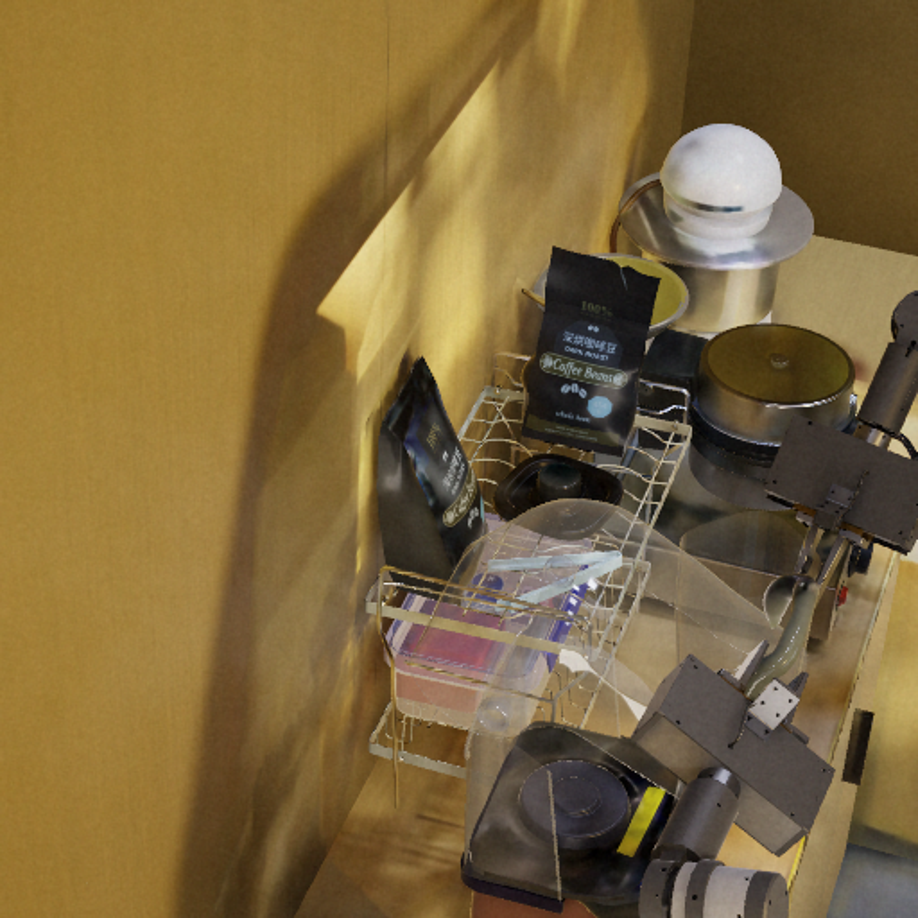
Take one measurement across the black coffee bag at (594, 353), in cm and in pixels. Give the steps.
Actual span ≈ 11.6 cm
Opposite edges: (538, 341), (643, 364)
Apparent span = sqrt((643 - 538)^2 + (364 - 341)^2) = 107 px
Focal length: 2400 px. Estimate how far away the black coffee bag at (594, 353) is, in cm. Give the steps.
Distance = focal length * actual span / apparent span = 2400 * 11.6 / 107 = 260.2 cm
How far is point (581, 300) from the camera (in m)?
2.551
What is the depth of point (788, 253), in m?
3.106
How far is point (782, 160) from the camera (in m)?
3.485
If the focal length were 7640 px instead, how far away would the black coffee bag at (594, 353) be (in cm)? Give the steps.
Distance = focal length * actual span / apparent span = 7640 * 11.6 / 107 = 828.3 cm
